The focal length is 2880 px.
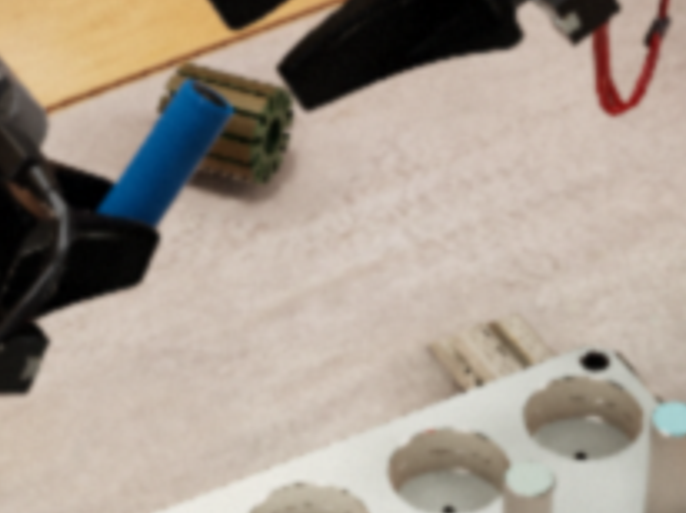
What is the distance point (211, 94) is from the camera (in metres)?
0.909

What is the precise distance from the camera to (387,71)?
2.912 feet

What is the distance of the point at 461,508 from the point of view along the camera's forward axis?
959 millimetres

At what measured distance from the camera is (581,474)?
94.3cm

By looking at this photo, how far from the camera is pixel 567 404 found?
0.986 m

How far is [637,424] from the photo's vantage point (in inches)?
38.29

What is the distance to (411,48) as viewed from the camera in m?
0.888

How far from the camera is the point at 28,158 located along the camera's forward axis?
2.468 ft

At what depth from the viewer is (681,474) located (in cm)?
90.4
